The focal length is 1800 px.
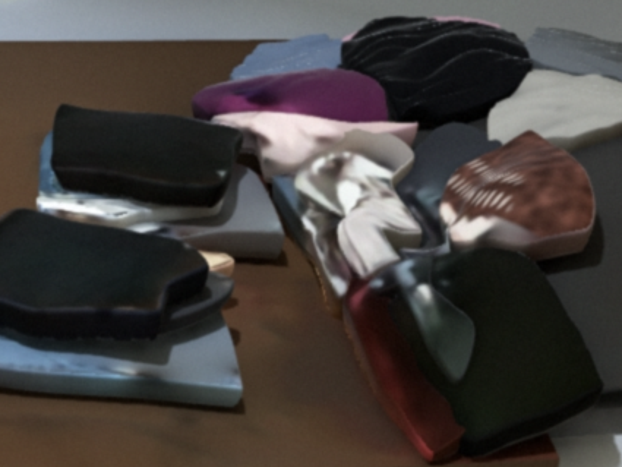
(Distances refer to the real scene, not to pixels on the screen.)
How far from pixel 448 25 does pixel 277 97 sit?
0.328 m

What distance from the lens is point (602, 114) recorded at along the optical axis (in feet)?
7.213

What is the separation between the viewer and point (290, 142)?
7.102ft

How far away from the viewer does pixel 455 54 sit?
2.348m

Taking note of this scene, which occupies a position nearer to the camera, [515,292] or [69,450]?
[69,450]

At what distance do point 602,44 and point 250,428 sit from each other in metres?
0.920

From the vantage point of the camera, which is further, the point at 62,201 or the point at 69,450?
the point at 62,201

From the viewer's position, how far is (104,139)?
211.8 cm

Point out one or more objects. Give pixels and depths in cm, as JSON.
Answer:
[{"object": "purple garment", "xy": [274, 90], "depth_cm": 224.0}, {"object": "black shirt", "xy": [518, 349], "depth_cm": 184.4}, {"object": "folded black garment", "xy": [133, 300], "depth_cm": 183.3}]

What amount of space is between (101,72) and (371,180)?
0.570 metres

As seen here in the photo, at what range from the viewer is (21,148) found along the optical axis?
2.322m

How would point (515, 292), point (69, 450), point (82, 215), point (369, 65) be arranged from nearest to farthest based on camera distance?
1. point (69, 450)
2. point (515, 292)
3. point (82, 215)
4. point (369, 65)

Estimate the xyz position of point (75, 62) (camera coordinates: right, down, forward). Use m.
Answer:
(-0.335, -0.243, 2.564)

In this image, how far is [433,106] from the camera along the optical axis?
7.393ft

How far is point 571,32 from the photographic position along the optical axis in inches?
100.94

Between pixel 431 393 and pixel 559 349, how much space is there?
5.53 inches

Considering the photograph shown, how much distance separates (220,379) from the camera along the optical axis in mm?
1835

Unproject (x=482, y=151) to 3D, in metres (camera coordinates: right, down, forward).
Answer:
(0.207, -0.099, 2.179)
